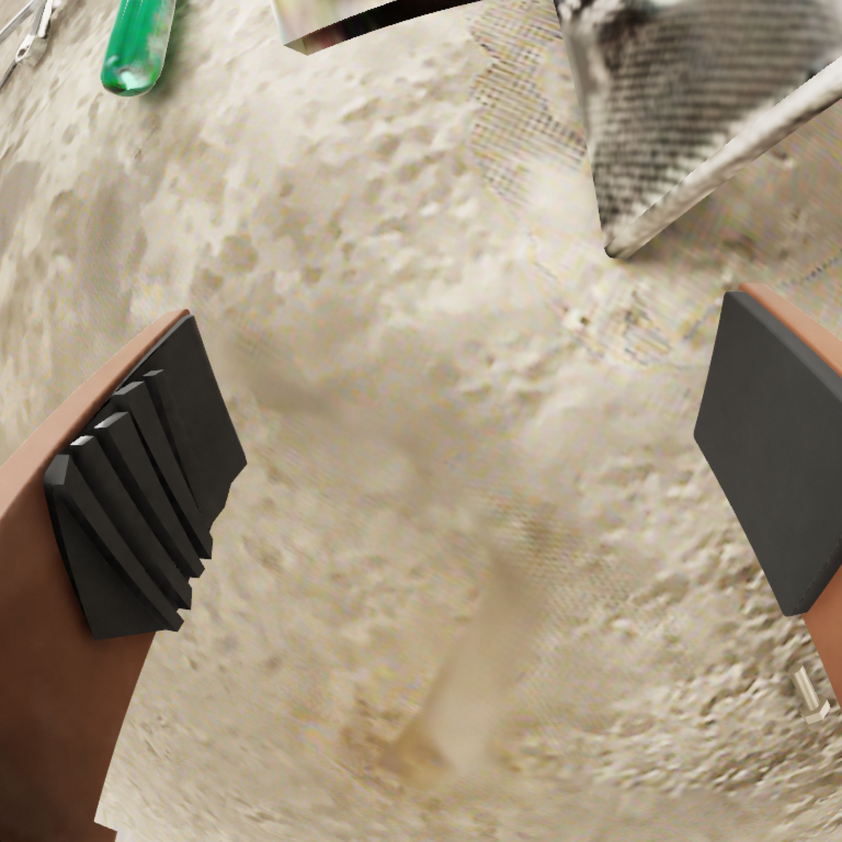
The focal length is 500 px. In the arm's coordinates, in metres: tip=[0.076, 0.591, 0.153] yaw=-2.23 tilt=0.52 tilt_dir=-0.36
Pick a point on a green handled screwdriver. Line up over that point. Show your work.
Green handled screwdriver: pixel (128, 70)
Where the gripper would land: (514, 362)
Offset right in the picture ~ -0.142 m
Offset up in the picture ~ 0.131 m
Picture right, in the arm's axes = (cos(yaw), sin(yaw)) = (cos(-2.23), sin(-2.23)) = (-0.612, -0.790)
Picture up, in the arm's axes = (-sin(yaw), cos(yaw)) = (0.790, -0.612)
Move = offset right * picture right + offset up * picture up = -0.142 * (-0.612, -0.790) + 0.131 * (0.790, -0.612) = (0.190, 0.032) m
Goal = tip + move = (0.076, 0.591) + (0.190, 0.032) = (0.266, 0.623) m
Length of the move = sqrt(0.190**2 + 0.032**2) = 0.193 m
Lined up already (within 0.02 m)? 0.193 >= 0.02, so no
